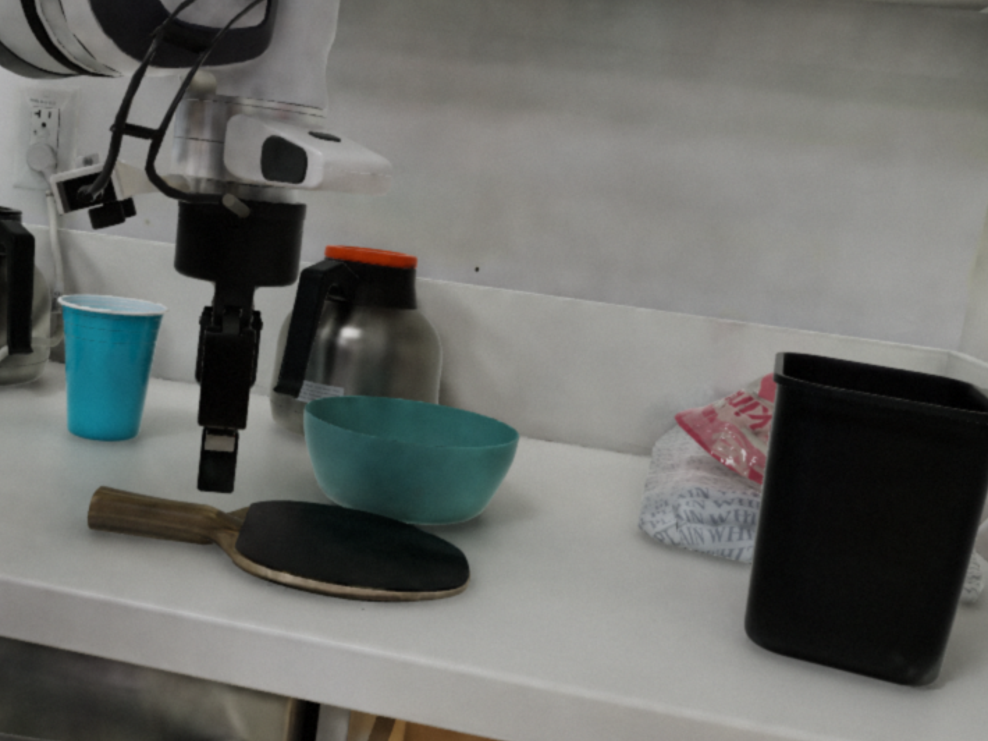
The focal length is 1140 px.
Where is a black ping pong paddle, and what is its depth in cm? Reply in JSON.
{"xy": [427, 568], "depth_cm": 73.4}
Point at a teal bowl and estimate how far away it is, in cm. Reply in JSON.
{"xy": [434, 475], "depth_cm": 81.9}
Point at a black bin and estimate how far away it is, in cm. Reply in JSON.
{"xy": [841, 577], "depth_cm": 65.2}
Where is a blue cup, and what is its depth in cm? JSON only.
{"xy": [109, 412], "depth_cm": 97.2}
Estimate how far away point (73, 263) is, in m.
1.286
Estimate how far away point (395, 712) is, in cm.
62.1
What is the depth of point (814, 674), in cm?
65.7
